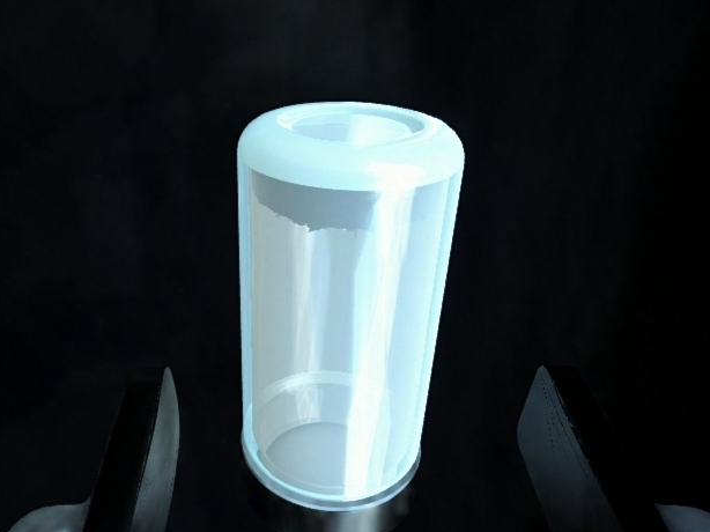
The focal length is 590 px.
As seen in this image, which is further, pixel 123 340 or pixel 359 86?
pixel 123 340

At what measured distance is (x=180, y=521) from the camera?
0.189 m

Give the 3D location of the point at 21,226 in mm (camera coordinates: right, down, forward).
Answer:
(-81, -10, 135)

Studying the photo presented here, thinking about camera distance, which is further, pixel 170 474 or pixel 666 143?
pixel 666 143

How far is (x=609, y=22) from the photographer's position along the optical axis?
0.131 m

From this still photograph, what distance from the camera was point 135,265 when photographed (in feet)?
0.471

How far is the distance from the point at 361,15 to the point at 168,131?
49 millimetres

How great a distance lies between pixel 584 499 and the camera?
0.097 meters

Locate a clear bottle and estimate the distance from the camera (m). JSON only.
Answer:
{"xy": [348, 329], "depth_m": 0.108}

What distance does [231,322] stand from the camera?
155mm

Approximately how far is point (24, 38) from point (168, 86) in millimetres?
31

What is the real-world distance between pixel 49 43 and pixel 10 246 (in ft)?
0.167

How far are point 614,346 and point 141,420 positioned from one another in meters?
0.132

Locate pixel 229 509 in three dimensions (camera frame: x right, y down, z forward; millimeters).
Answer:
(-41, 78, 189)

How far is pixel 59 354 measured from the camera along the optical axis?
0.153 metres

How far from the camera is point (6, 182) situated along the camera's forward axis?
0.129 meters

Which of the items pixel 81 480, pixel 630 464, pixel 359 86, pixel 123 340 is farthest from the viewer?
pixel 81 480

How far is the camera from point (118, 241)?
0.140 m
